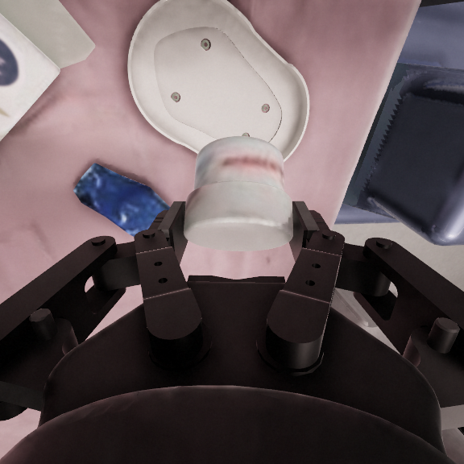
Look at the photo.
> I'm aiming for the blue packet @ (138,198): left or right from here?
left
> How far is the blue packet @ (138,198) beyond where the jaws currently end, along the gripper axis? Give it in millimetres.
roughly 114 millimetres
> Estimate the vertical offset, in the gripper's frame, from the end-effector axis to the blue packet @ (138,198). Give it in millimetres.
down by 33 millimetres
